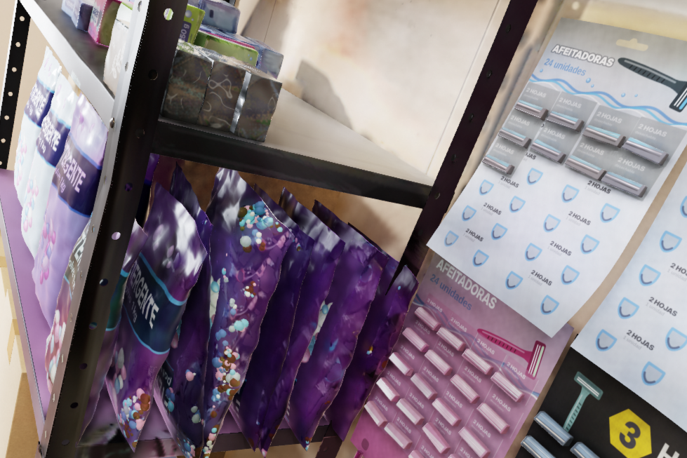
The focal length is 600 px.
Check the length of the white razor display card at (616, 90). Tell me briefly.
I make the white razor display card at (616, 90) about 29.8cm.
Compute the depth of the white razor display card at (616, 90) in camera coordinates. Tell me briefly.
The white razor display card at (616, 90) sits about 60.4cm away.
